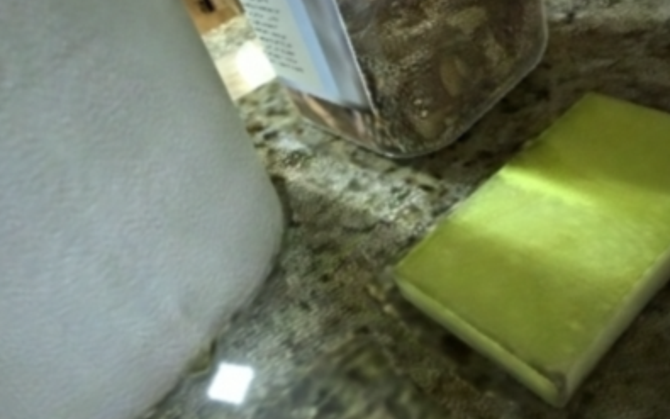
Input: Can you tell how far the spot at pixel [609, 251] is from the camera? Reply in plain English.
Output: I'd estimate 17.7 cm.
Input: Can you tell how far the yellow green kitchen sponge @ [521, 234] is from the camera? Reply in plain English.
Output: I'd estimate 19.3 cm.
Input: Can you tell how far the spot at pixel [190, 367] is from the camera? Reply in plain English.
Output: I'd estimate 21.7 cm.
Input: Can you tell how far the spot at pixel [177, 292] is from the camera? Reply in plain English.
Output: I'd estimate 20.5 cm.
